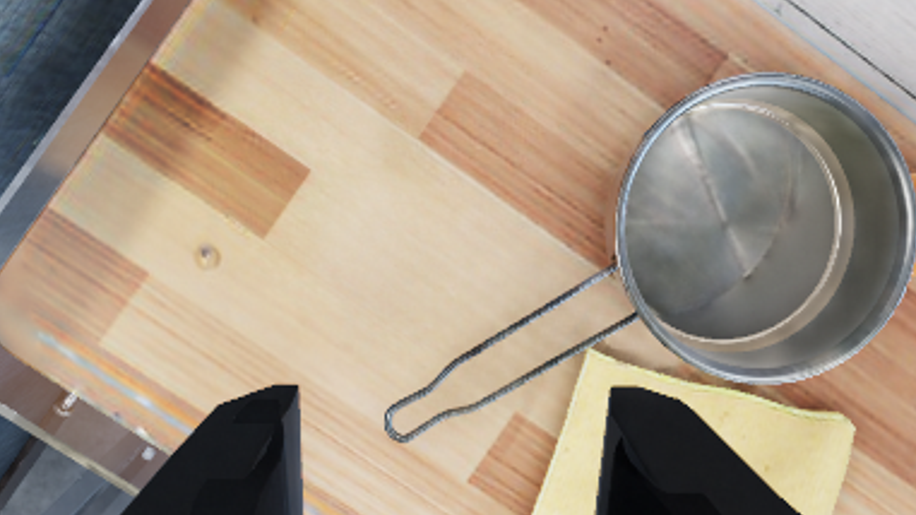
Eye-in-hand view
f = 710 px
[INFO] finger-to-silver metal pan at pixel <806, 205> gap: 212 millimetres
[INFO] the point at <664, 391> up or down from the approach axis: Down
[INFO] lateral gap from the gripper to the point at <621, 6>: Right: 67 millimetres
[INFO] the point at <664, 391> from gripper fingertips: 173 millimetres
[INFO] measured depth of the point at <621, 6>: 255 millimetres
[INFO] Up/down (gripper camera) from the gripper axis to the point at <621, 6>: Up
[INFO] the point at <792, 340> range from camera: 253 millimetres
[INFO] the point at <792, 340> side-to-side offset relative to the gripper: Right: 127 millimetres
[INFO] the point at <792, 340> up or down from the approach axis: Down
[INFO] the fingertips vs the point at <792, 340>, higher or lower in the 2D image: Lower
